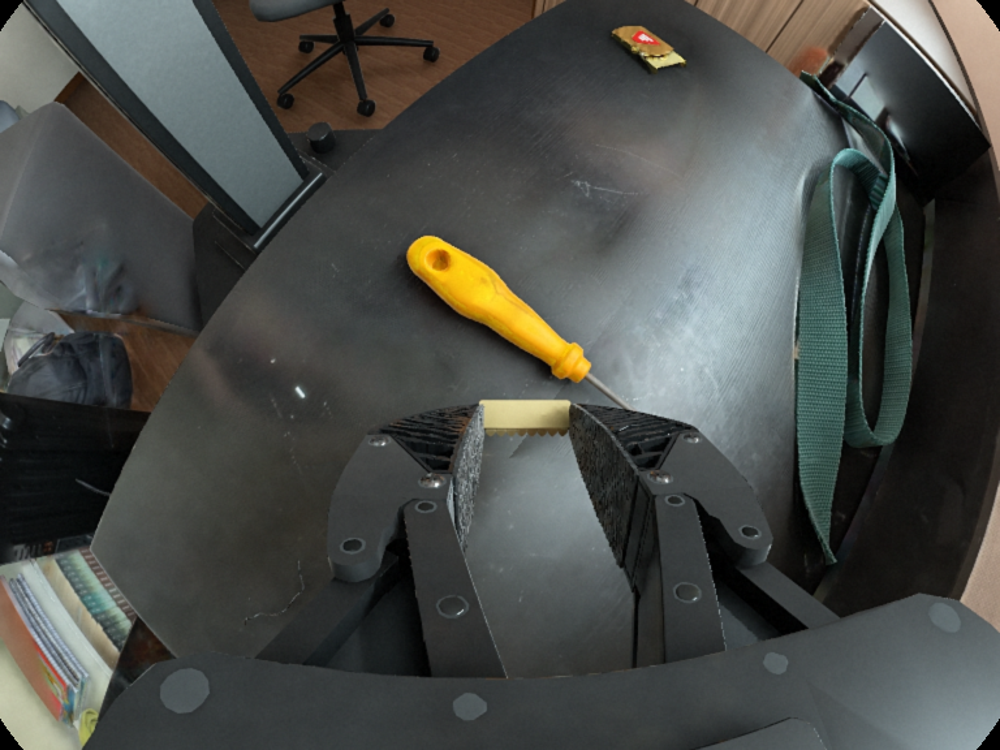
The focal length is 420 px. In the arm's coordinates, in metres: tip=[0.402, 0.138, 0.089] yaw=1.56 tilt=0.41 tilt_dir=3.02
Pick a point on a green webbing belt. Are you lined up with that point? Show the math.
Green webbing belt: pixel (819, 343)
Spot straight below the gripper: (516, 420)
Error right in the picture: about 0.183 m
Error up in the picture: about 0.041 m
Picture right, in the arm's axes = (cos(yaw), sin(yaw)) = (cos(1.56), sin(1.56)) = (0.011, 1.000)
Picture up, in the arm's axes = (-sin(yaw), cos(yaw)) = (-1.000, 0.011)
Move = error right * picture right + error up * picture up = 0.183 * (0.011, 1.000) + 0.041 * (-1.000, 0.011) = (-0.039, 0.183) m
New position = tip + move = (0.402, 0.138) + (-0.039, 0.183) = (0.363, 0.321) m
Distance to move = sqrt((-0.039)^2 + 0.183^2) = 0.187 m
Lined up (within 0.02 m)? 0.187 >= 0.02, so no
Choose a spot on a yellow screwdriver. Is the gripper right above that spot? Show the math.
Yellow screwdriver: pixel (456, 281)
Spot straight below the gripper: (516, 420)
Error right in the picture: about -0.029 m
Error up in the picture: about 0.062 m
Picture right, in the arm's axes = (cos(yaw), sin(yaw)) = (cos(1.56), sin(1.56)) = (0.011, 1.000)
Picture up, in the arm's axes = (-sin(yaw), cos(yaw)) = (-1.000, 0.011)
Move = error right * picture right + error up * picture up = -0.029 * (0.011, 1.000) + 0.062 * (-1.000, 0.011) = (-0.062, -0.028) m
New position = tip + move = (0.402, 0.138) + (-0.062, -0.028) = (0.340, 0.110) m
Distance to move = sqrt((-0.062)^2 + (-0.028)^2) = 0.068 m
Lined up (within 0.02 m)? 0.068 >= 0.02, so no
